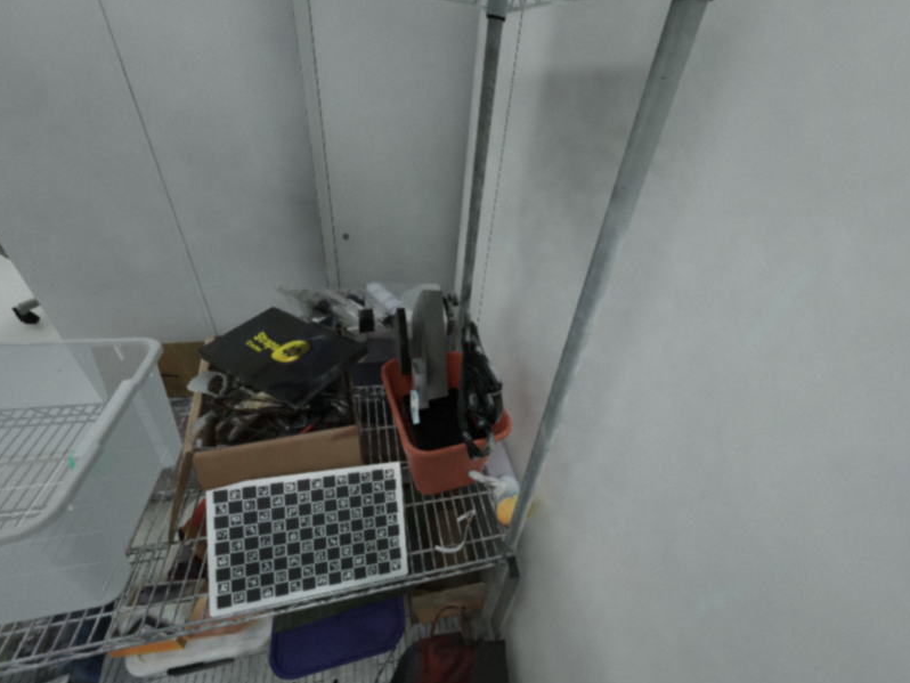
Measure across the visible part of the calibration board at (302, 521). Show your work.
Physical size ≈ 19.9 cm
Opposite edges: (296, 474), (312, 594)
Size in pixels = sqrt((312 - 296)^2 + (594 - 474)^2) = 121 px
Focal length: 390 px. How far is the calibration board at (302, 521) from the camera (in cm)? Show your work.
Depth = focal length * physical size / size in pixels = 390 * 19.9 / 121 = 64.1 cm
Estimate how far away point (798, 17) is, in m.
0.281
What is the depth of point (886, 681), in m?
0.248
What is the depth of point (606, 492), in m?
0.553
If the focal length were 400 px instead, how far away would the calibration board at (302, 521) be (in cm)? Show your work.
Depth = focal length * physical size / size in pixels = 400 * 19.9 / 121 = 65.8 cm
